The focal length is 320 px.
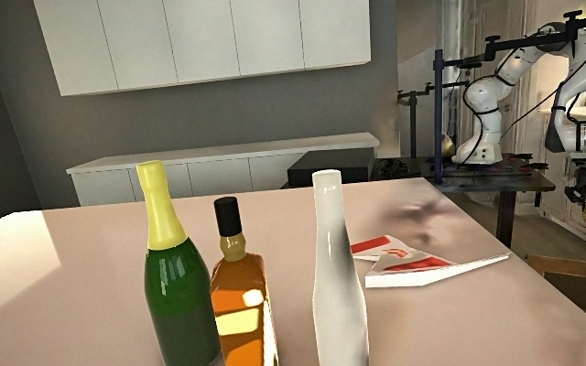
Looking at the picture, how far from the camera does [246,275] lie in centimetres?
42.2

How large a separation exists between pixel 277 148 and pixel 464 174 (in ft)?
4.016

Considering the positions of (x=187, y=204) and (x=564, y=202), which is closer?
(x=187, y=204)

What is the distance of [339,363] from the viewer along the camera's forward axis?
0.353 metres

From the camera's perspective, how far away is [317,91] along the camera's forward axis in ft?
8.728

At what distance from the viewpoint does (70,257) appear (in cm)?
92.4

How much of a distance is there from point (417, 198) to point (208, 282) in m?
0.804

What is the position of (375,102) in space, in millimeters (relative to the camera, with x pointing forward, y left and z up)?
(2628, -679, 664)

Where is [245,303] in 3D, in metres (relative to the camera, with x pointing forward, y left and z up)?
(0.426, 0.063, -0.160)

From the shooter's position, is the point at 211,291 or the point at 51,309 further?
the point at 51,309

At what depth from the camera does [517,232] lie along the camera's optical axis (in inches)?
102.94

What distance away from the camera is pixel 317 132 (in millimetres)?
2754

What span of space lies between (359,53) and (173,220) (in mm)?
2058

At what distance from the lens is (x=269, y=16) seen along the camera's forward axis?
2.149 m

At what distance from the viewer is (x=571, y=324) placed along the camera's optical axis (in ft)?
1.596

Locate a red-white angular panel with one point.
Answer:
(441, 268)

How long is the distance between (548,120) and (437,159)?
1868mm

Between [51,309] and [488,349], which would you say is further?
[51,309]
